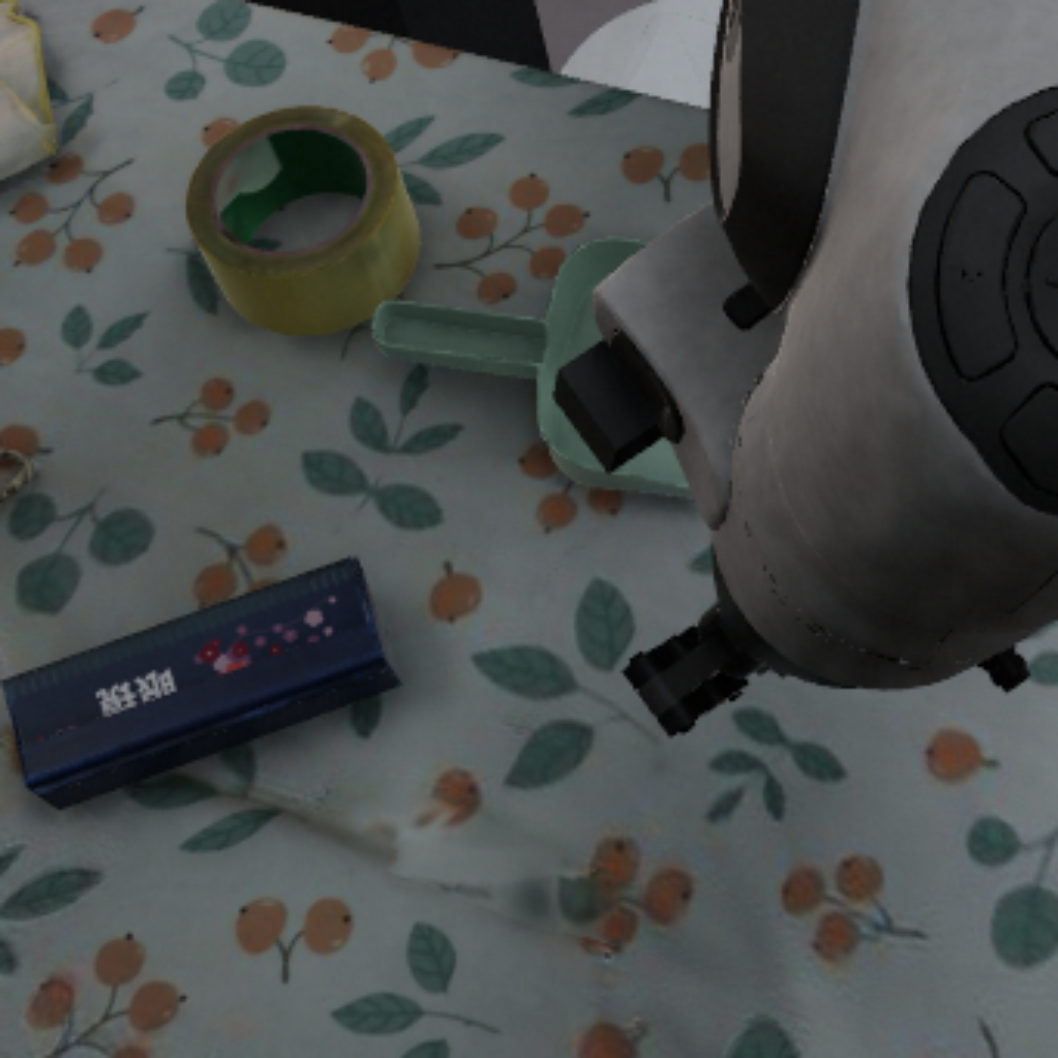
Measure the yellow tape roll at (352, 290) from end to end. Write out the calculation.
Actual size: about 11.3 cm
Opposite edges: (254, 118), (356, 322)
Size in the image = sqrt((356 - 254)^2 + (322 - 118)^2) = 228 px
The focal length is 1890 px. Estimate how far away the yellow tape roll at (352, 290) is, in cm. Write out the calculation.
Distance from the camera = focal length * actual size / size in the image = 1890 * 11.3 / 228 = 93.7 cm
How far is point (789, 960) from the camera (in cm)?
78.4
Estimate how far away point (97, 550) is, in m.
0.89
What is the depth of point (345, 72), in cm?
100.2
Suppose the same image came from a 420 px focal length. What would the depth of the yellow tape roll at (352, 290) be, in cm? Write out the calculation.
Distance from the camera = focal length * actual size / size in the image = 420 * 11.3 / 228 = 20.8 cm
